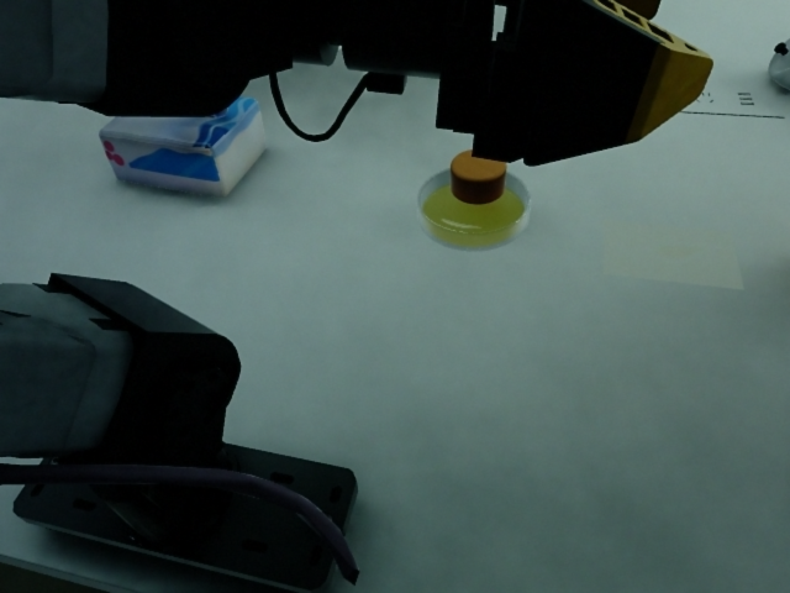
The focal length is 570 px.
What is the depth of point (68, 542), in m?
0.350
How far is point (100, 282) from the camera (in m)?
0.267
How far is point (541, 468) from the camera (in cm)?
36.0
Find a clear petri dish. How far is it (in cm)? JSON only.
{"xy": [440, 226], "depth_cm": 49.1}
